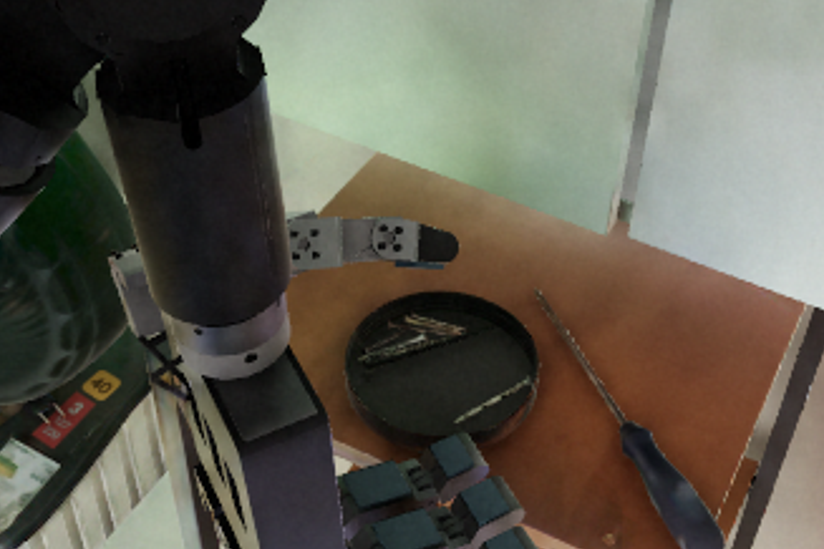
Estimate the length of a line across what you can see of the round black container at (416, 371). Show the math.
Actual span ~ 12.2 cm
Opposite edges: (345, 371), (538, 371)
Span in the image = 538 - 345 = 193 px
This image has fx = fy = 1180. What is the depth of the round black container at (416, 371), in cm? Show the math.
Depth = focal length * actual span / span in the image = 1180 * 12.2 / 193 = 74.6 cm
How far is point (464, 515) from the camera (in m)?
0.614
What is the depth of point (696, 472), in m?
0.709
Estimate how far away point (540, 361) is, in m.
0.765
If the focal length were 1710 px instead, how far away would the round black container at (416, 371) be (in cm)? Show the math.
Depth = focal length * actual span / span in the image = 1710 * 12.2 / 193 = 108.1 cm
